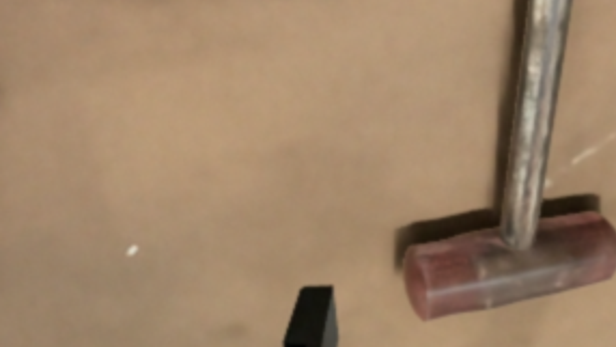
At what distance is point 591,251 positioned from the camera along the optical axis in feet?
1.06

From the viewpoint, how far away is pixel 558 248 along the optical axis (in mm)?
322

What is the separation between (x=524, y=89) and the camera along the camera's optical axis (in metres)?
0.28

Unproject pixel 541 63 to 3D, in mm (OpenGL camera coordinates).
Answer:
(82, 38, -272)

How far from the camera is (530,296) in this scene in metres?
0.33

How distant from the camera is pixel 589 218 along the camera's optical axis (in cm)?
33.3

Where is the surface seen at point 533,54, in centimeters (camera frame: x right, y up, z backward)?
(7.9, 4.1, -27.2)

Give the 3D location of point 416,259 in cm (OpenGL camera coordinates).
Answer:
(4.5, -3.4, -32.2)

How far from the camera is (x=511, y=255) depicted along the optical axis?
320mm

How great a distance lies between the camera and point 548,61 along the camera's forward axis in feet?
0.89

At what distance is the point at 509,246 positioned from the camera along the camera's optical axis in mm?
322

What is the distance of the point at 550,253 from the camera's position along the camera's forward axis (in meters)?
0.32
